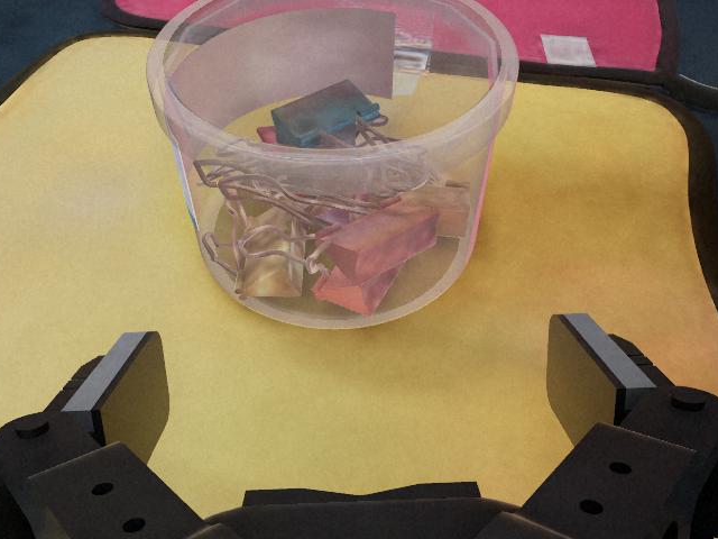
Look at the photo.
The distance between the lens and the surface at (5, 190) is 24 cm.
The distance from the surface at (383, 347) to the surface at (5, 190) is 15 cm.
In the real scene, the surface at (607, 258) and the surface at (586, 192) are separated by 3 cm, point to point.
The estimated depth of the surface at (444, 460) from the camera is 17 cm.
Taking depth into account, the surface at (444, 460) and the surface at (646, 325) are 8 cm apart.
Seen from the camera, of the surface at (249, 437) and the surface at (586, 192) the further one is the surface at (586, 192).
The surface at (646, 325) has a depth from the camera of 20 cm.
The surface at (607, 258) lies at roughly 22 cm from the camera.
